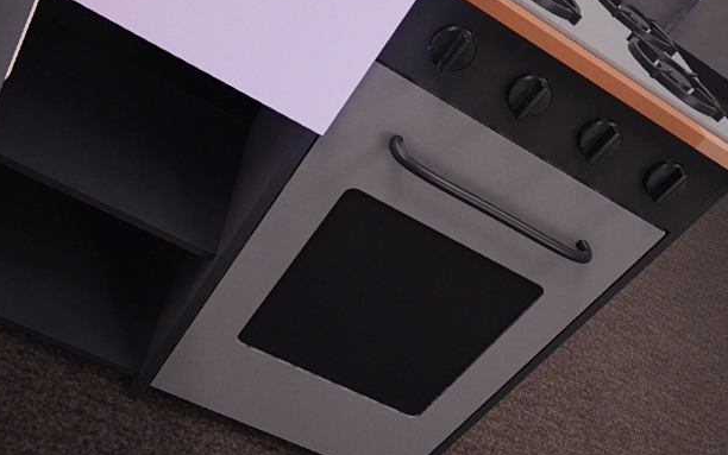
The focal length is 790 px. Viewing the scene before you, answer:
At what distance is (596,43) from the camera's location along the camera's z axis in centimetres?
58.6

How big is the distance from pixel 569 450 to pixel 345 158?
0.721 m

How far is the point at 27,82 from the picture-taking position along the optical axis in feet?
2.420

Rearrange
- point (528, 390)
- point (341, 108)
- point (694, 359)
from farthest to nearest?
point (694, 359) > point (528, 390) > point (341, 108)

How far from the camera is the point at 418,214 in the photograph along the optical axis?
658mm

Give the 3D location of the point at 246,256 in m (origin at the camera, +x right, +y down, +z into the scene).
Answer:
(-0.101, 0.025, 0.686)

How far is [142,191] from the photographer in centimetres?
71.7

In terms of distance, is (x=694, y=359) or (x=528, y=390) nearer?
(x=528, y=390)

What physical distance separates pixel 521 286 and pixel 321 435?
0.274 meters

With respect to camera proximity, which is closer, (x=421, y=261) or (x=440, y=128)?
(x=440, y=128)

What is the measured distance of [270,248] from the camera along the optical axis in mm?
681

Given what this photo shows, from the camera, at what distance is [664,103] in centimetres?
59.2

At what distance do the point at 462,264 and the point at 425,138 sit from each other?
13.3 centimetres

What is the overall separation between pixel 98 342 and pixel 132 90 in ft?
0.852

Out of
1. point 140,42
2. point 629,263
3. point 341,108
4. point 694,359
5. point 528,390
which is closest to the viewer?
point 341,108

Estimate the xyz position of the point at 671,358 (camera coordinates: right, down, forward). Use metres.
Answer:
(0.609, 0.259, 1.568)

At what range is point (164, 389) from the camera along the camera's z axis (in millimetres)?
787

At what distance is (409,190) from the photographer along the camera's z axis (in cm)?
64.4

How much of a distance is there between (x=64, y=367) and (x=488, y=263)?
42.7 centimetres

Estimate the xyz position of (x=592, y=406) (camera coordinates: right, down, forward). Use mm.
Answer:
(369, 289, 1275)

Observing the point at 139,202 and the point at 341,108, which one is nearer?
the point at 341,108

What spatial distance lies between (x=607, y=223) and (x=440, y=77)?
0.197 m

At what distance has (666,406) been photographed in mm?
1414
